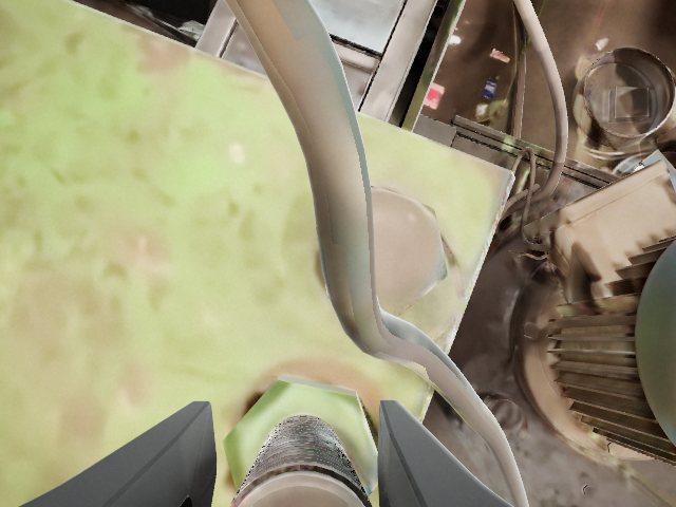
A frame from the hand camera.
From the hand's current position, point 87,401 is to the left.
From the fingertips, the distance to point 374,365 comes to 7.9cm.
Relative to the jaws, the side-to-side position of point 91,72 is 7.6cm left.
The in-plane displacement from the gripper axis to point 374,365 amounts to 1.8cm right and 3.2cm down.
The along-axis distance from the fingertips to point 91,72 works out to 11.9cm.
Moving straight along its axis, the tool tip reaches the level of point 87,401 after 6.5cm.
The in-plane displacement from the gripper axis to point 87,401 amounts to 7.0cm left and 4.2cm down.
